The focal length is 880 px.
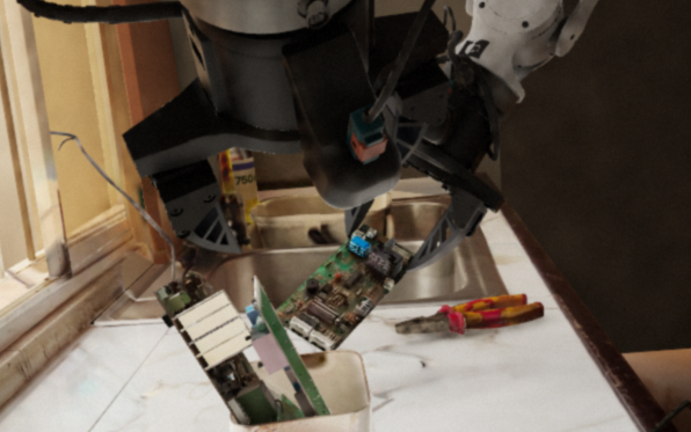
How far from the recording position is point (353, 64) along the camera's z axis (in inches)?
12.45

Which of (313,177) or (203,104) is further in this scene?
(203,104)

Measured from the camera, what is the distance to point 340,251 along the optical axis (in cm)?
82.0

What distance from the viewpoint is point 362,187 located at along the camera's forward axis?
31.9 centimetres

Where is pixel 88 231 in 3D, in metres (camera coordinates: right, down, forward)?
(-0.365, 0.021, 1.239)

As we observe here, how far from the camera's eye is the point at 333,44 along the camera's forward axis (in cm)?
31.3

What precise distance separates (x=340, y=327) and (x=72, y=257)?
545 mm

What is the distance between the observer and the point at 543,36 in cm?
80.0

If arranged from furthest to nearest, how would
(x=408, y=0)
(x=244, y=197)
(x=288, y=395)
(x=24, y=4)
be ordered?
1. (x=408, y=0)
2. (x=244, y=197)
3. (x=288, y=395)
4. (x=24, y=4)

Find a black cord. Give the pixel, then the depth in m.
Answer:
[659, 427], 0.675 m

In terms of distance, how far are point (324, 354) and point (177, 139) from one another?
1.134 ft

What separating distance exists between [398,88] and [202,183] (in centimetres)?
9.9

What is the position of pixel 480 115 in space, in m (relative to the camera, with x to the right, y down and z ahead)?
(0.122, -0.091, 0.796)

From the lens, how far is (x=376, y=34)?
38.7 cm

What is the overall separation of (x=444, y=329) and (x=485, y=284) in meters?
0.210

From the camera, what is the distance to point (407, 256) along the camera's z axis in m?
0.814

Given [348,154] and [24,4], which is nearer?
[348,154]

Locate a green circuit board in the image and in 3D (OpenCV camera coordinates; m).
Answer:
[263, 336], at (-0.055, 0.081, 0.589)

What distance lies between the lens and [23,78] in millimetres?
1071
